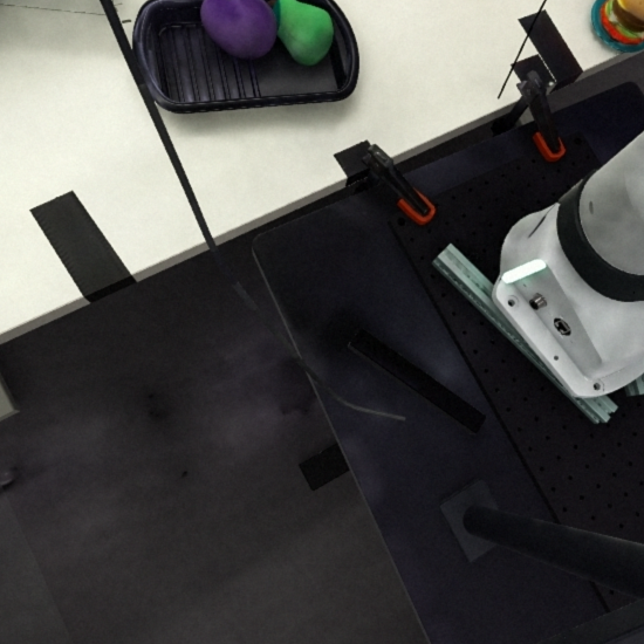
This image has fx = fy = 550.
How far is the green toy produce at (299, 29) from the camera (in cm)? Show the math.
Actual span ≈ 6.8 cm
Edge pixels: (278, 36), (331, 19)
Apparent span = √((331 - 278)² + (36 - 19)²) = 56 px
Distance from the camera = focal length × actual span / apparent span = 550 × 6.8 / 56 = 66.8 cm
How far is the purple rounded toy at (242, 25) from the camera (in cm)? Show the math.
Actual span ≈ 8.4 cm
Edge pixels: (202, 25), (277, 25)
Apparent span = 277 - 202 = 75 px
Distance from the camera = focal length × actual span / apparent span = 550 × 8.4 / 75 = 61.6 cm
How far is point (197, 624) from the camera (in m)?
1.206
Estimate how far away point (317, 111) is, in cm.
68.2
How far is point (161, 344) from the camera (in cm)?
131.8
